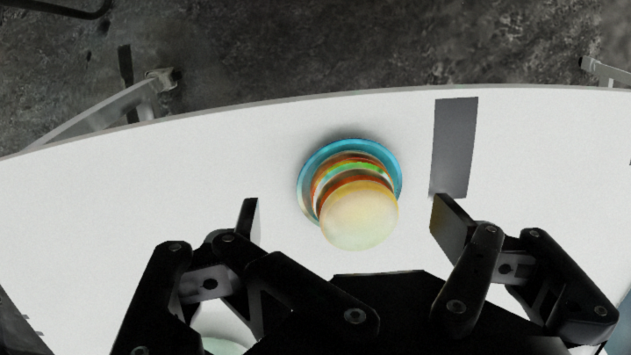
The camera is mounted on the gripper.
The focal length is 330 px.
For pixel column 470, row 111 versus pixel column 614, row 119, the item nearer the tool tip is pixel column 470, row 111.
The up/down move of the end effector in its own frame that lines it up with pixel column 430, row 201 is 6.1 cm down.
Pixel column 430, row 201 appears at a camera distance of 31.7 cm.
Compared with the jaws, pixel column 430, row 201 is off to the right.
